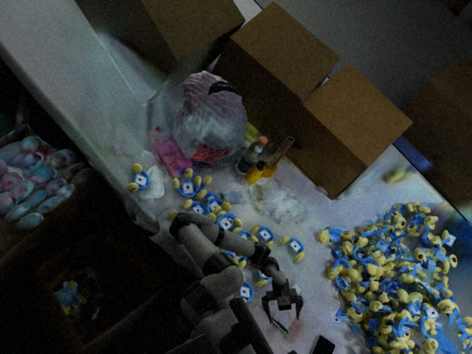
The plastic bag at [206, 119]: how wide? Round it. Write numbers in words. twenty-eight centimetres
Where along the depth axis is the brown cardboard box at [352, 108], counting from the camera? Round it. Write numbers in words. two hundred sixty-six centimetres
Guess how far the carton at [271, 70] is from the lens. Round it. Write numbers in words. two hundred fifty-eight centimetres
